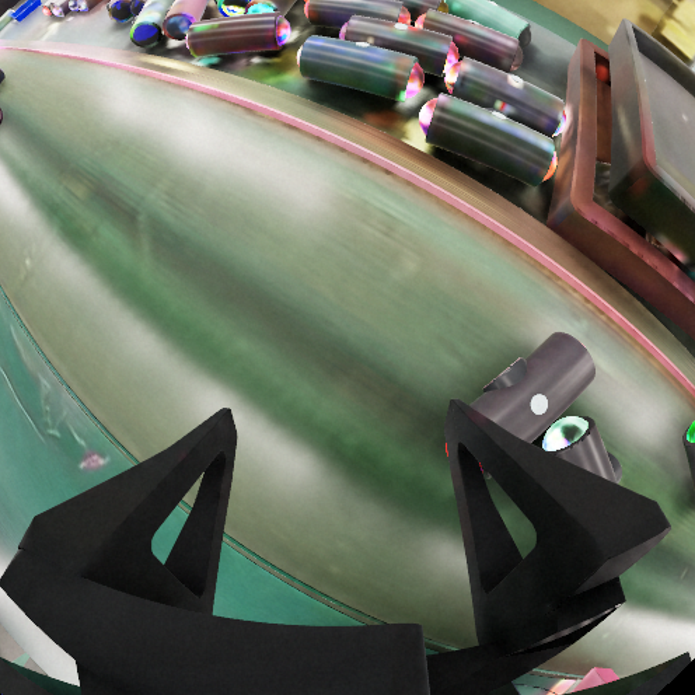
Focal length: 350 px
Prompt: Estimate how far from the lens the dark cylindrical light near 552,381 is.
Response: 0.179 m

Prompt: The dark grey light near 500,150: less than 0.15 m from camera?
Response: No

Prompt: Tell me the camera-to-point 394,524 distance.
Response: 0.211 m

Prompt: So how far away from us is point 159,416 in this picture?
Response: 0.219 m

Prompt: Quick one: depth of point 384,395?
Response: 0.222 m

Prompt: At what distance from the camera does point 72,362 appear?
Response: 0.222 m

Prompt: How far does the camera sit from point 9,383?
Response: 0.218 m

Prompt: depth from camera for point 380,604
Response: 0.203 m

